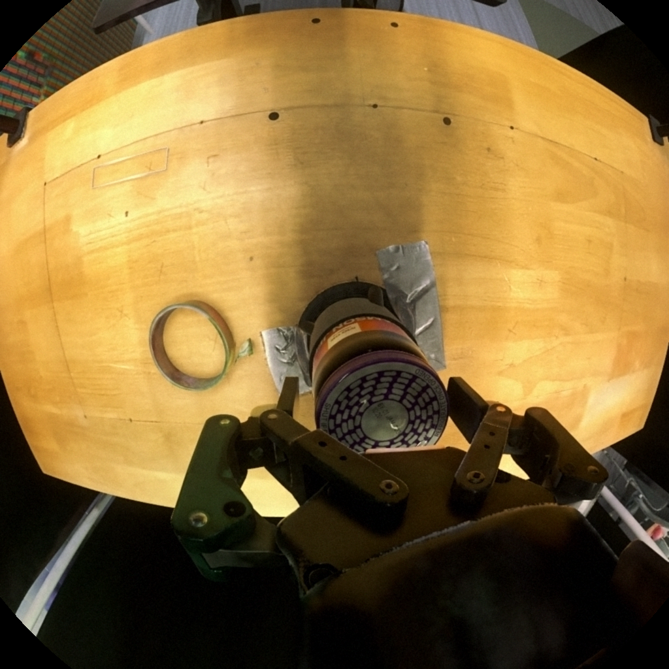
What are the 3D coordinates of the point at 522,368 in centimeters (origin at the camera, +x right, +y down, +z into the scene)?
(21.1, 3.8, 28.0)

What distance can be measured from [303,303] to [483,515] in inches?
8.50

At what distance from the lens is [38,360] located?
0.838 feet

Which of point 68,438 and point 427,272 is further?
point 68,438

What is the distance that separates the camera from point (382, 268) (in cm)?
24.7

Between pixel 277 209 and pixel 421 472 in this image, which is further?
pixel 277 209

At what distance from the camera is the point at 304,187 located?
0.741ft

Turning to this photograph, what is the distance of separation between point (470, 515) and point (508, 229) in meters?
0.268

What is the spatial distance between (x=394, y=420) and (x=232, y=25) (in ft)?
1.274

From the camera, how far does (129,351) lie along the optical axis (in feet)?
0.846

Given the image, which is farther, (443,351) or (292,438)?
(443,351)

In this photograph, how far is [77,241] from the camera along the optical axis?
0.729 feet

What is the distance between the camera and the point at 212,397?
27.4 centimetres

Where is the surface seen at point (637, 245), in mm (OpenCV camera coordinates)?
(433, -127, 243)

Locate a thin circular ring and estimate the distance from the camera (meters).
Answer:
[191,381], 0.258 meters

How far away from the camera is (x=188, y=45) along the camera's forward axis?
17.1 centimetres

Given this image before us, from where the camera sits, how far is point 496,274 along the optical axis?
0.252 meters

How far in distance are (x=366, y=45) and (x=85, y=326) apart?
0.420 m
